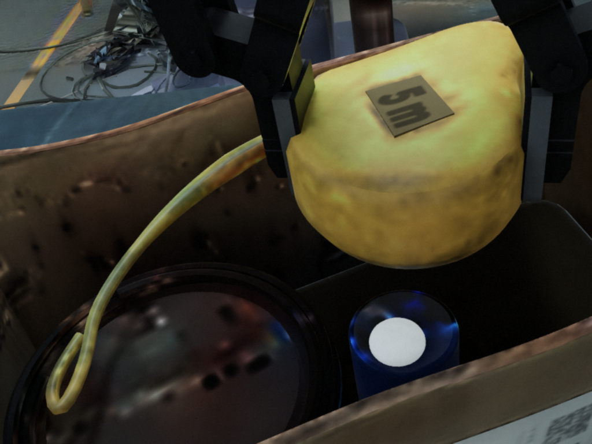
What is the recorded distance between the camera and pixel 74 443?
0.607 ft

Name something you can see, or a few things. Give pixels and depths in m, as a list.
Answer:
- yellow tape measure [446,140]: 0.181 m

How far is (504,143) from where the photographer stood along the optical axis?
0.18 metres

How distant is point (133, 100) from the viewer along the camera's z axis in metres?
0.57

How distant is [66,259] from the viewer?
256 millimetres

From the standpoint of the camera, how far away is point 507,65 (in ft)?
0.68

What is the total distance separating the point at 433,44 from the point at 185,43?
8.1 cm

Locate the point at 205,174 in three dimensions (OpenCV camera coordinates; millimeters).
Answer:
(-29, -15, 222)

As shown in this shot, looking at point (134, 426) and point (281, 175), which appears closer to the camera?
point (134, 426)

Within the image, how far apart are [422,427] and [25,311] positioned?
16.5 centimetres

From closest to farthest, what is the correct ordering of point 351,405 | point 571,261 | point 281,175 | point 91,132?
point 351,405 → point 281,175 → point 571,261 → point 91,132

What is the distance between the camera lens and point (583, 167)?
263mm

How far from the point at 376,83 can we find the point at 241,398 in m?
0.10

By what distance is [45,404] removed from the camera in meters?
0.20

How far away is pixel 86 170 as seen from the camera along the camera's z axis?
242 mm

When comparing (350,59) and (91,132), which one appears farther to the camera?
(91,132)

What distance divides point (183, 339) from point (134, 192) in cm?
6.7

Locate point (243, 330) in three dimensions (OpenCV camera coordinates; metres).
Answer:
(-0.016, 0.032, 0.205)
